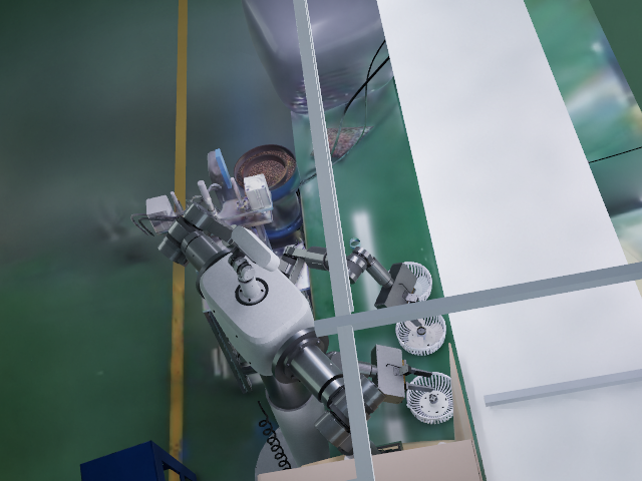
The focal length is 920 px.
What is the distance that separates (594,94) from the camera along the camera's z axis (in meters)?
3.511

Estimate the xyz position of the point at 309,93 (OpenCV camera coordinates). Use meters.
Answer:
(-0.029, -0.366, 2.291)

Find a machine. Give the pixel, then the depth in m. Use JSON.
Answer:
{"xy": [252, 205], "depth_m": 3.058}

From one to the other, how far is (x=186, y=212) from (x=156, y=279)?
5.575 ft

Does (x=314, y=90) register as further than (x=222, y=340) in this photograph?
No

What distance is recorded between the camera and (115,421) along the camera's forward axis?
12.754ft

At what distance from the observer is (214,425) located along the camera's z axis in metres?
3.794

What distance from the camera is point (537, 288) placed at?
1820mm

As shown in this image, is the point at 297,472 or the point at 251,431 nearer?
the point at 297,472

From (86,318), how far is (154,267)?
15.66 inches

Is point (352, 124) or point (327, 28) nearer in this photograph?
point (327, 28)

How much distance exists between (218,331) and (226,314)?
44.68 inches

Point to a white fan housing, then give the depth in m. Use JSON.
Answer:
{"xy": [425, 345], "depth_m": 2.948}

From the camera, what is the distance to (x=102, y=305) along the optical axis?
14.083 feet

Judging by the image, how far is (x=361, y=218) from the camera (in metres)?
3.331

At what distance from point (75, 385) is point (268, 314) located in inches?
77.77

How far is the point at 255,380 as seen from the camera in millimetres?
3895

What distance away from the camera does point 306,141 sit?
3625 millimetres

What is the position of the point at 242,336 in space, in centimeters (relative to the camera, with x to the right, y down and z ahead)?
(-20.2, 24.5, 235.1)
